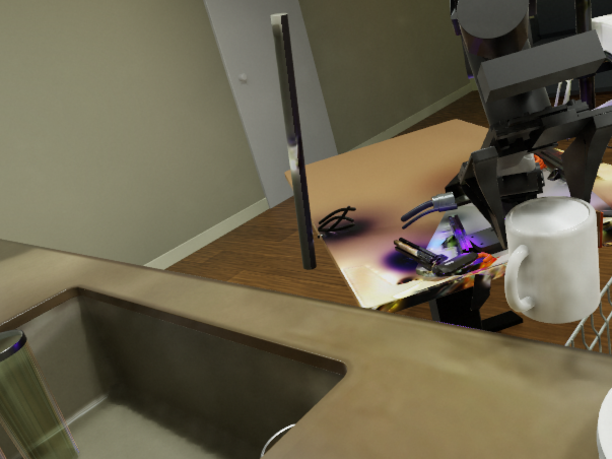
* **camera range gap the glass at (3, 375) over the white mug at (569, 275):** 37.6 cm
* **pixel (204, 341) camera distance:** 82.4 cm
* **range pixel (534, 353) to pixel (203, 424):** 61.2 cm
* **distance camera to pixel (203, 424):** 95.6 cm
